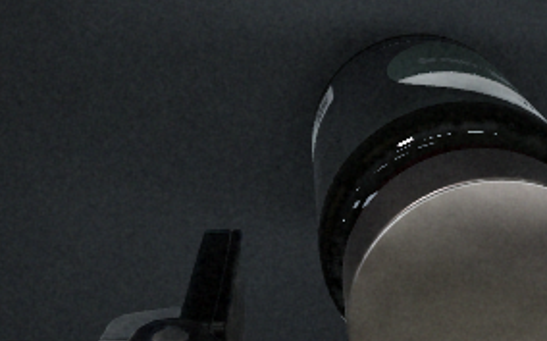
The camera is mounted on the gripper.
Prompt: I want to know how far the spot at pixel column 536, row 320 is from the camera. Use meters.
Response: That's 0.162 m.

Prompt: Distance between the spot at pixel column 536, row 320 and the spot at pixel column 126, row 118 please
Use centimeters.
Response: Around 15.2 cm.

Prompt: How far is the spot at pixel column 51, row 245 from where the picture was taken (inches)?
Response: I'd estimate 11.3 in.

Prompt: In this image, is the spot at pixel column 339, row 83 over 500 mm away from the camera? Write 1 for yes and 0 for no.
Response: 0

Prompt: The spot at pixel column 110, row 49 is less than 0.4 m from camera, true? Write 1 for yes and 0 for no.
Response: 1

